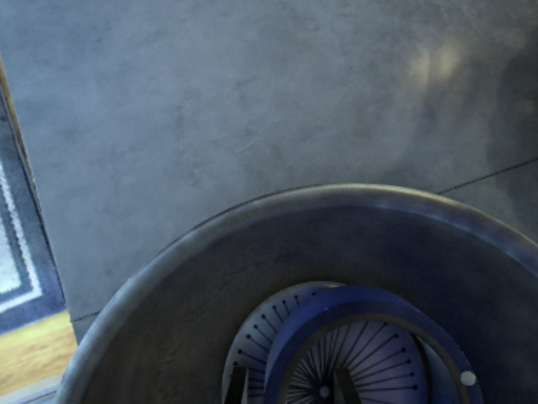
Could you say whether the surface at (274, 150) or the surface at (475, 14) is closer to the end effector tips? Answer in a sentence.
The surface at (274, 150) is the nearer one.

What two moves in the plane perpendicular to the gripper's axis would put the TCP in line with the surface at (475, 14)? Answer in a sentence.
Go 11.6 cm to the right and 20.7 cm up.

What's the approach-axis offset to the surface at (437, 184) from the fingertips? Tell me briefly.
About 1.4 cm.

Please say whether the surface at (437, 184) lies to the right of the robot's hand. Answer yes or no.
Yes.

